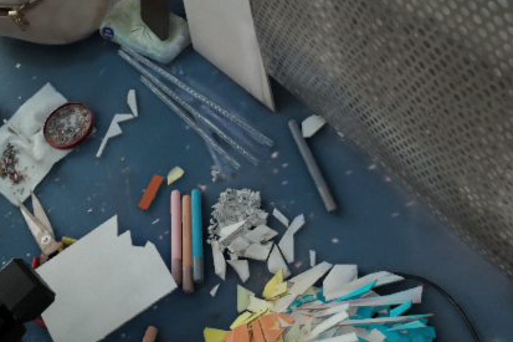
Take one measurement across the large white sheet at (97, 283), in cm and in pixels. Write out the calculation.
True size ≈ 15.2 cm
Edge pixels: (43, 321), (155, 245)
Size in the image = √((155 - 43)² + (321 - 245)²) = 135 px
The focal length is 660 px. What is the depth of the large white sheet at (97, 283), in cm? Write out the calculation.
Distance = focal length × true size / size in the image = 660 × 15.2 / 135 = 74.3 cm
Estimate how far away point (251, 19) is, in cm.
74.1
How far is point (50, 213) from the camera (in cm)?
85.4
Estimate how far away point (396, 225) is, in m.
0.735
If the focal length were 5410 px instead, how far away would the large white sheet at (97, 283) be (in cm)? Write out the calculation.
Distance = focal length × true size / size in the image = 5410 × 15.2 / 135 = 609.1 cm
